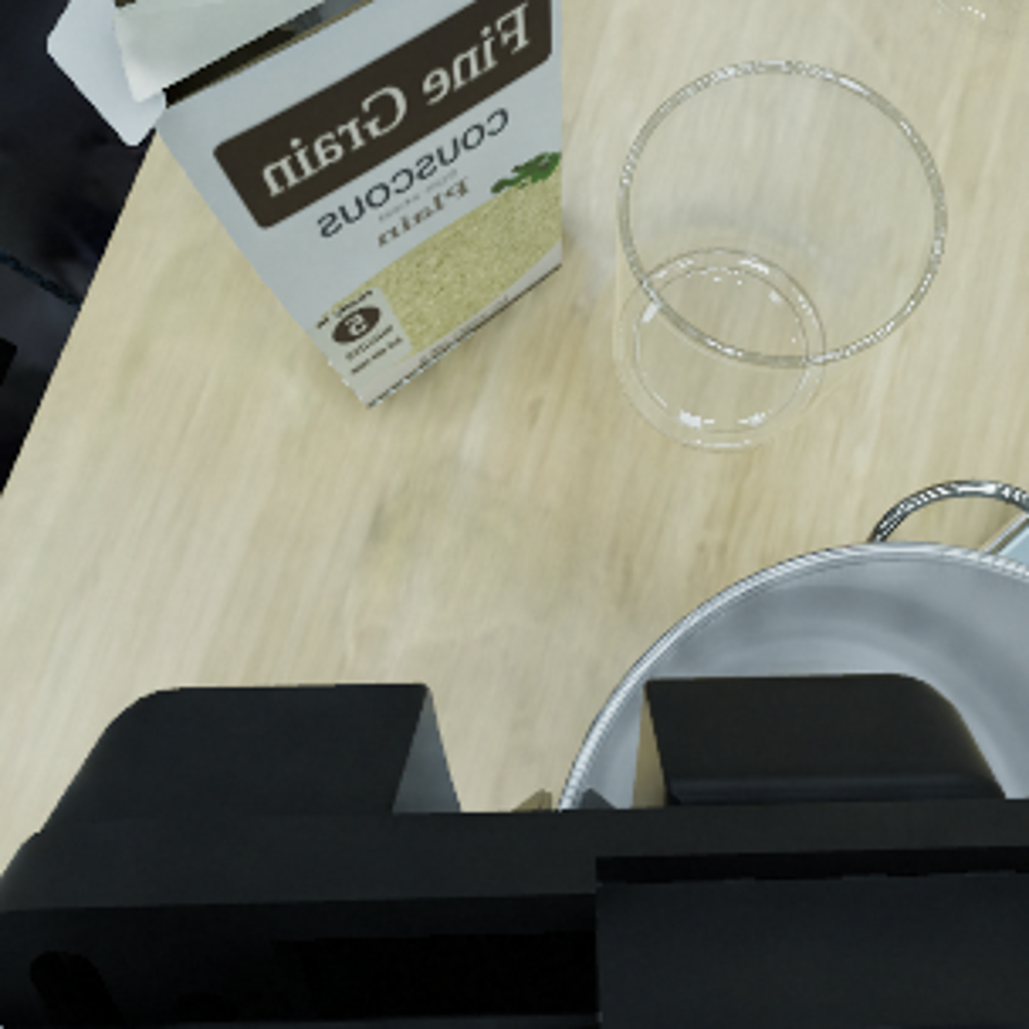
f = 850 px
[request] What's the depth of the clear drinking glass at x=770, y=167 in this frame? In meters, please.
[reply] Approximately 0.273 m.
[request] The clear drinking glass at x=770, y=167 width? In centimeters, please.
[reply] Approximately 11.3 cm.
